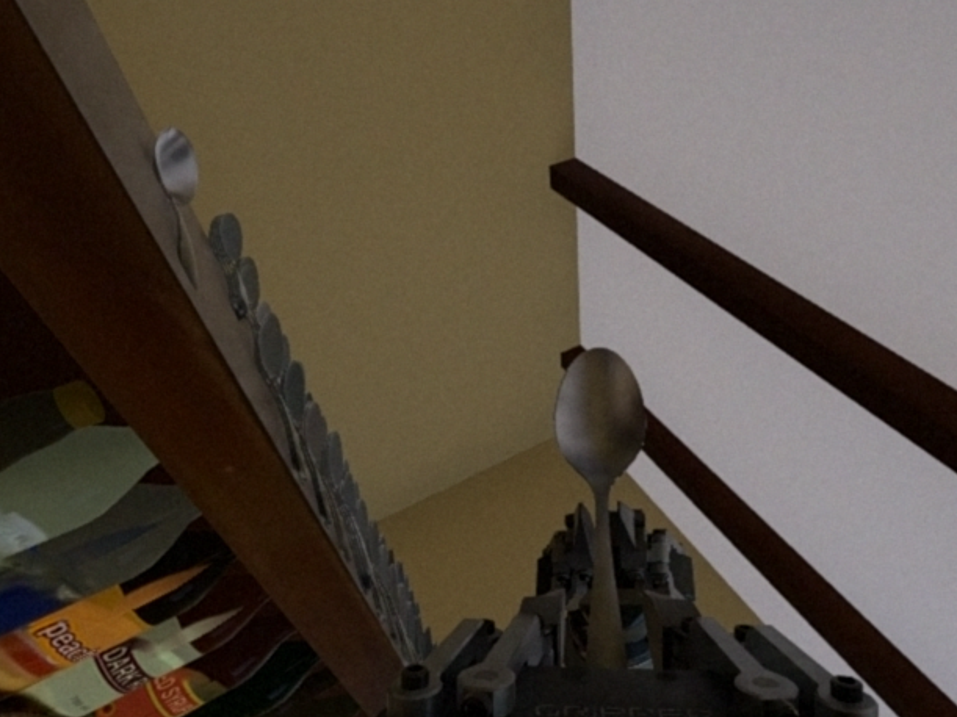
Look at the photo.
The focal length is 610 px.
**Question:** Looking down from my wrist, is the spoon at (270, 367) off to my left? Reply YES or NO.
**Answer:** YES

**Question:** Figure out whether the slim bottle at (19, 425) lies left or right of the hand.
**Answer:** left

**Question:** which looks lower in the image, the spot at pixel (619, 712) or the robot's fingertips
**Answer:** the spot at pixel (619, 712)

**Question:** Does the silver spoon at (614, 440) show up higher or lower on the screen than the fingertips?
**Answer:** higher

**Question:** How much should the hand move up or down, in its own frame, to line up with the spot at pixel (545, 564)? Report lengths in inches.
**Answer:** 0.9 down

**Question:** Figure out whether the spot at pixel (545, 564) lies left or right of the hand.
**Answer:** left

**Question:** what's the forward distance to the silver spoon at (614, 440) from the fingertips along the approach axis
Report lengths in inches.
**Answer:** 2.7

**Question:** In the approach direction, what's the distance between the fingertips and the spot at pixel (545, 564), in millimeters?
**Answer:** 130

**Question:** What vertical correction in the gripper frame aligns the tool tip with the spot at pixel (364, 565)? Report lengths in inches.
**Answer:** 2.4 down

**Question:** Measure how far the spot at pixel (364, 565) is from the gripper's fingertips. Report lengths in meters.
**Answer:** 0.328

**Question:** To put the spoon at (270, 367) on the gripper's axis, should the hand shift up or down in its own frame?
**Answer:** up

